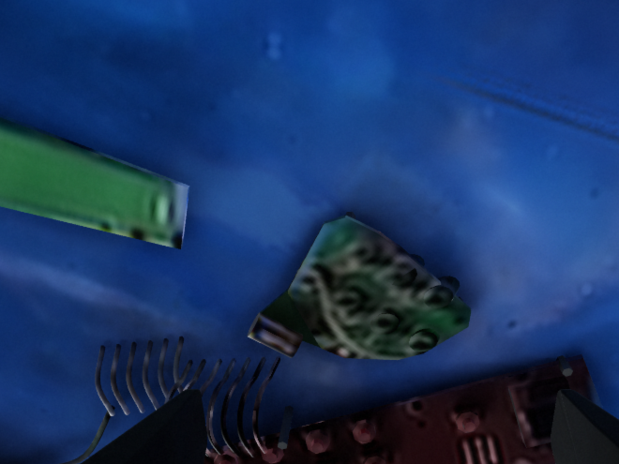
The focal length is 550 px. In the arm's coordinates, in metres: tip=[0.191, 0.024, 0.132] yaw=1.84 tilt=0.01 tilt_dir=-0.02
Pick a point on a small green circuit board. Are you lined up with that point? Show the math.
Small green circuit board: pixel (348, 284)
Where the gripper would land: (375, 310)
Error right in the picture ≈ -0.007 m
Error up in the picture ≈ 0.008 m
Picture right, in the arm's axes = (cos(yaw), sin(yaw)) = (cos(1.84), sin(1.84)) = (-0.266, 0.964)
Picture up, in the arm's axes = (-sin(yaw), cos(yaw)) = (-0.964, -0.266)
Move = error right × picture right + error up × picture up = -0.007 × (-0.266, 0.964) + 0.008 × (-0.964, -0.266) = (-0.006, -0.009) m
Goal = tip + move = (0.191, 0.024) + (-0.006, -0.009) = (0.185, 0.015) m
Length of the move = √((-0.006)² + (-0.009)²) = 0.011 m
Lined up (within 0.02 m)? 0.011 < 0.02, so yes
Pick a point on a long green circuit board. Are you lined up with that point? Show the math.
Long green circuit board: pixel (81, 189)
Where the gripper would land: (375, 310)
Error right in the picture ≈ -0.068 m
Error up in the picture ≈ 0.037 m
Picture right, in the arm's axes = (cos(yaw), sin(yaw)) = (cos(1.84), sin(1.84)) = (-0.266, 0.964)
Picture up, in the arm's axes = (-sin(yaw), cos(yaw)) = (-0.964, -0.266)
Move = error right × picture right + error up × picture up = -0.068 × (-0.266, 0.964) + 0.037 × (-0.964, -0.266) = (-0.018, -0.075) m
Goal = tip + move = (0.191, 0.024) + (-0.018, -0.075) = (0.173, -0.051) m
Length of the move = √((-0.018)² + (-0.075)²) = 0.077 m
Lined up (within 0.02 m)? 0.077 ≥ 0.02, so no
